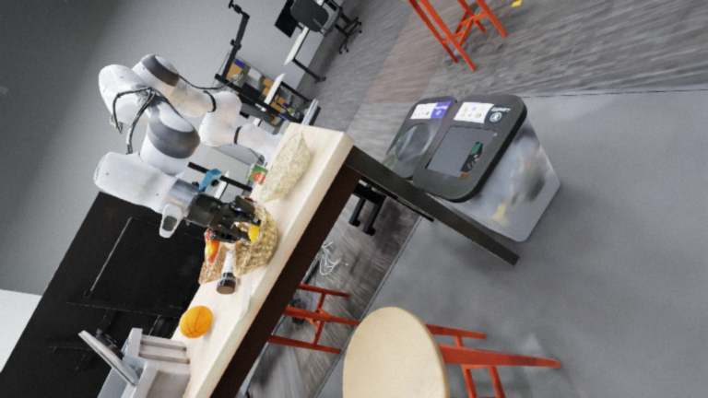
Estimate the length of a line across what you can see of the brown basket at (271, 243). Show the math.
Physical span ≈ 16.0 cm
Edge pixels: (237, 278), (270, 214)
Span in the image = √((270 - 237)² + (278 - 214)²) = 72 px
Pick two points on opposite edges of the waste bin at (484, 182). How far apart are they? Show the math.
Physical span ≈ 39.1 cm
Edge pixels: (465, 213), (527, 110)
Span in the image = √((527 - 465)² + (213 - 110)²) = 120 px
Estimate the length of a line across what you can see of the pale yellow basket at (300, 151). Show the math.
Physical span ≈ 19.7 cm
Edge pixels: (264, 202), (305, 141)
Span in the image = √((305 - 264)² + (202 - 141)²) = 73 px
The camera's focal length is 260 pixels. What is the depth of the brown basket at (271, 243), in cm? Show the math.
Distance = focal length · physical span / span in the image = 260 · 16.0 / 72 = 57.8 cm
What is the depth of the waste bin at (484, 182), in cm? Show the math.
Distance = focal length · physical span / span in the image = 260 · 39.1 / 120 = 84.7 cm
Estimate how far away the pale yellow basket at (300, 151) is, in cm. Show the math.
Distance = focal length · physical span / span in the image = 260 · 19.7 / 73 = 70.2 cm
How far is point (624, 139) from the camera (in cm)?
100.7
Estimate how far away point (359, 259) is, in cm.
198.8
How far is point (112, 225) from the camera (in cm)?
165.3
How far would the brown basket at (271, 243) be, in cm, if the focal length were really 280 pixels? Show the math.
Distance = focal length · physical span / span in the image = 280 · 16.0 / 72 = 62.2 cm
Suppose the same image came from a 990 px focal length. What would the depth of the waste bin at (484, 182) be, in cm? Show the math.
Distance = focal length · physical span / span in the image = 990 · 39.1 / 120 = 322.6 cm
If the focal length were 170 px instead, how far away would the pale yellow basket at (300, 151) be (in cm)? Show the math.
Distance = focal length · physical span / span in the image = 170 · 19.7 / 73 = 45.9 cm
